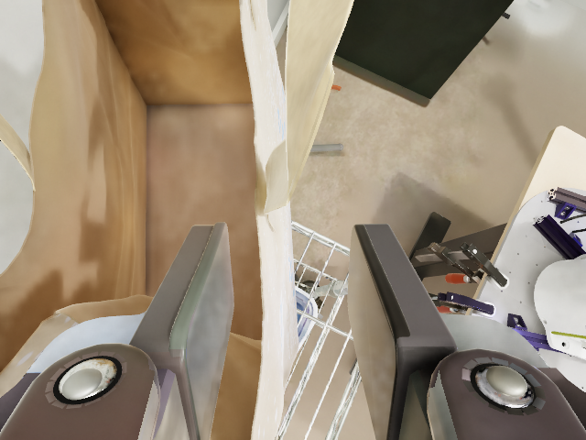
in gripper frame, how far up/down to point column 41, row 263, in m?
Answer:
Down by 0.033 meters.
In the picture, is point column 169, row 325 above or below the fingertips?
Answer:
Below.
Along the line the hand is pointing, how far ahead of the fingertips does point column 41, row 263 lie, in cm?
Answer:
5.8 centimeters.
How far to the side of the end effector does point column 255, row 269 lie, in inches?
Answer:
Left by 1.7 inches.
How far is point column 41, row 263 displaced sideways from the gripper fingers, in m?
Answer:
Left by 0.097 meters.
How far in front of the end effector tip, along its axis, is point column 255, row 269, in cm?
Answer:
32.6 centimeters.
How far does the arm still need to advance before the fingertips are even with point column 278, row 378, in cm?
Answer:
4.2 centimeters.
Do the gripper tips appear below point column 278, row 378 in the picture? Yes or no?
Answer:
No.
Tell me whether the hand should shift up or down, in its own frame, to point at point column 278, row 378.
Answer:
Down.
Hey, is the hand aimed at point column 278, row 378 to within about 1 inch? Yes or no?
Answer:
No.
